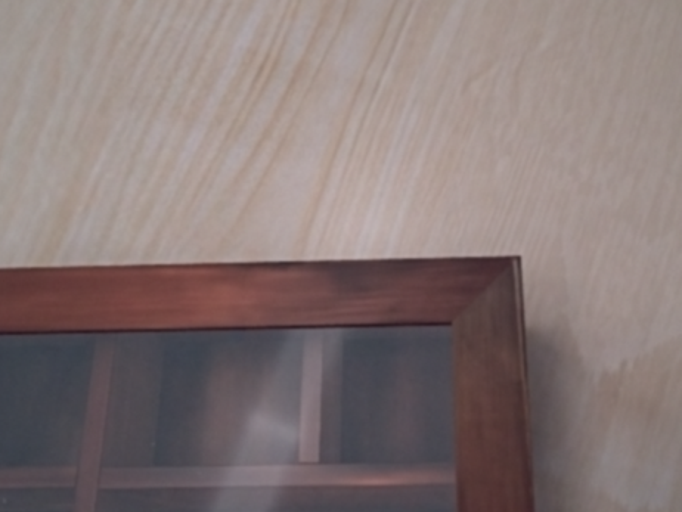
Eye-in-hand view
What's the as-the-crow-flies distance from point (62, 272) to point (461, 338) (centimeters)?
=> 12.4 centimeters.
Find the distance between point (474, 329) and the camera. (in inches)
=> 10.8 inches.
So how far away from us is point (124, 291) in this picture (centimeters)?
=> 29.1 centimeters.
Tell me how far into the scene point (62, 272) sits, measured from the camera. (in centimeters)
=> 29.6 centimeters.
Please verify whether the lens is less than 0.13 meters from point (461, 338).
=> No.
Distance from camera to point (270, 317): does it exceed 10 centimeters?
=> Yes.
